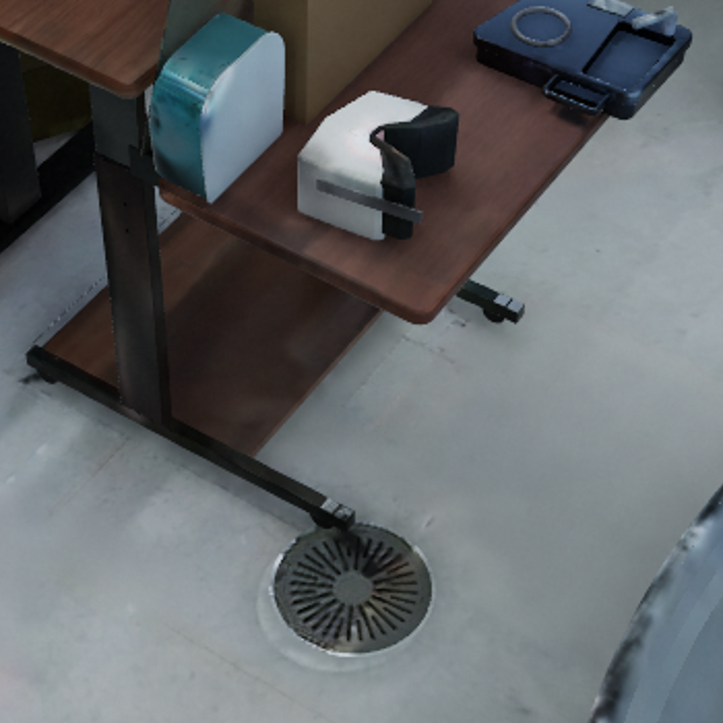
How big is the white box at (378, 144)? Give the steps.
Actual span ≈ 18.3 cm
Opposite edges: (359, 235), (390, 95)
Span in pixels = √((390 − 359)² + (235 − 95)²) = 143 px
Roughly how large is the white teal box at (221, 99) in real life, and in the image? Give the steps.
Actual span ≈ 22.4 cm
Opposite edges: (154, 167), (282, 39)
Span in pixels = √((282 − 154)² + (167 − 39)²) = 181 px
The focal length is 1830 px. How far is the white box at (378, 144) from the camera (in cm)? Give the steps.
Depth = focal length × actual span / span in pixels = 1830 × 18.3 / 143 = 234.2 cm
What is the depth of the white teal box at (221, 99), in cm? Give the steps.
Depth = focal length × actual span / span in pixels = 1830 × 22.4 / 181 = 226.5 cm
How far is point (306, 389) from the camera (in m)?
2.815
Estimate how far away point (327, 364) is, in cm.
284.9
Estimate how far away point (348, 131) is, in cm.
222.5
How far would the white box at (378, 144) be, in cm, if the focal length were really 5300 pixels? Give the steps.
Depth = focal length × actual span / span in pixels = 5300 × 18.3 / 143 = 678.3 cm
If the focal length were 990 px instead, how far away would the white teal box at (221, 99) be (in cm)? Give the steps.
Depth = focal length × actual span / span in pixels = 990 × 22.4 / 181 = 122.5 cm
